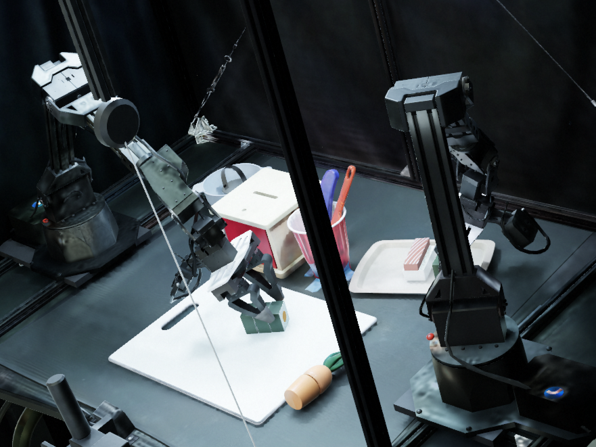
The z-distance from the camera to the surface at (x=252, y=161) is 2.72m.
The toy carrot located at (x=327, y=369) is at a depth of 2.01m.
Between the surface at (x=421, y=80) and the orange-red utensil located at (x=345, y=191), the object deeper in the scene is the orange-red utensil located at (x=345, y=191).
